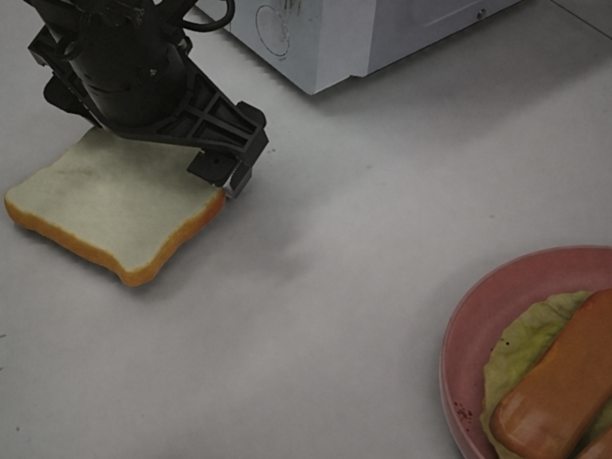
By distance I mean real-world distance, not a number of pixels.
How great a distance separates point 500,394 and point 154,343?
200 mm

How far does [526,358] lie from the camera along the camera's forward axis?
69.3 cm

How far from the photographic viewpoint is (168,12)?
68.8 cm

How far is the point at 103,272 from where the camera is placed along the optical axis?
0.755m

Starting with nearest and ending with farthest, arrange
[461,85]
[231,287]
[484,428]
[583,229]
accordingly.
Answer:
[484,428], [231,287], [583,229], [461,85]

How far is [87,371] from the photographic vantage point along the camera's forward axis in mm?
701

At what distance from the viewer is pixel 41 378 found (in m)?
0.695

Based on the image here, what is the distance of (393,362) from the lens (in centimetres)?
72.0

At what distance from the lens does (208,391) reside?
2.284 ft

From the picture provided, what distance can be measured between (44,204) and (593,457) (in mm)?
357

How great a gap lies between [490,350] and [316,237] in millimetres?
136

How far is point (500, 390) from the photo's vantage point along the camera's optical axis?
0.680m

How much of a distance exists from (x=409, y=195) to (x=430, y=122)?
0.080 m

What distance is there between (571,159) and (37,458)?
42.1 cm

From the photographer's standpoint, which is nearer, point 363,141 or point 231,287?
point 231,287

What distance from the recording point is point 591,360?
0.685 metres

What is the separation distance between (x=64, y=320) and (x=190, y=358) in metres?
0.080

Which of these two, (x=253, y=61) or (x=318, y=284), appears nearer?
(x=318, y=284)

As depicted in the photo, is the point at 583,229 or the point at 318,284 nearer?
the point at 318,284

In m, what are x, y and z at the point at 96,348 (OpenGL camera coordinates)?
(-0.121, -0.069, -0.713)

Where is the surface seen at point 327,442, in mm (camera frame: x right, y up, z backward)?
(12, -117, -677)

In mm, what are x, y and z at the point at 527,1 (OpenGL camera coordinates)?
(179, 184, -993)

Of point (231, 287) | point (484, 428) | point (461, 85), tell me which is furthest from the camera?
point (461, 85)
